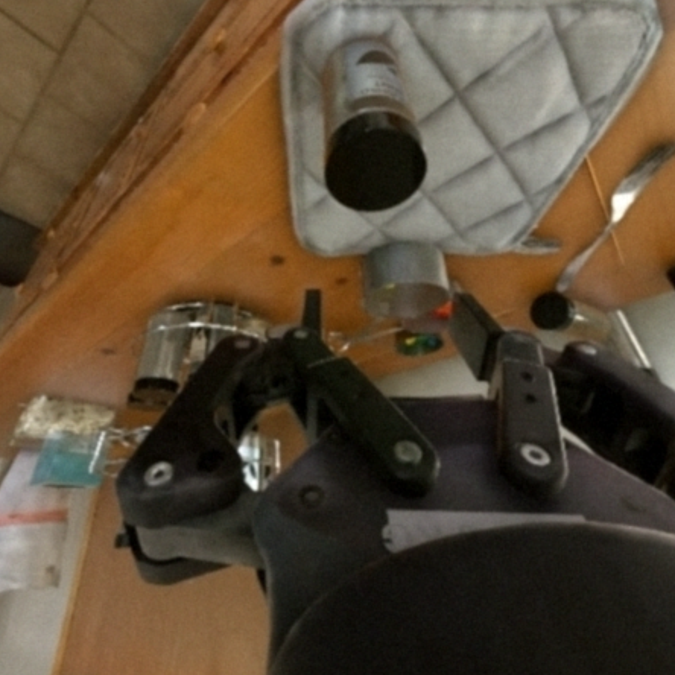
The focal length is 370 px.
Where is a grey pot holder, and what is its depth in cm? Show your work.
Position in the image: (535, 99)
Opposite edges: (282, 117), (618, 115)
Span in the image = sqrt((618 - 282)^2 + (117 - 115)^2) = 336 px
True span ≈ 21.4 cm
Depth = focal length * true span / span in the image = 370 * 21.4 / 336 = 23.6 cm
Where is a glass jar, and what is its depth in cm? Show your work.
Position in the image: (359, 85)
Opposite edges: (323, 96), (402, 76)
Span in the image = sqrt((402 - 323)^2 + (96 - 76)^2) = 81 px
True span ≈ 3.8 cm
Depth = focal length * true span / span in the image = 370 * 3.8 / 81 = 17.4 cm
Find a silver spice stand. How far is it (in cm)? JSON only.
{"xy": [186, 309], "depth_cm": 43.0}
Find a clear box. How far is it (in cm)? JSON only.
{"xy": [84, 417], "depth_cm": 71.9}
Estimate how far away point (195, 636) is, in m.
0.612
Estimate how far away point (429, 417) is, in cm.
9.1
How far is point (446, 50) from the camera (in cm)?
19.7
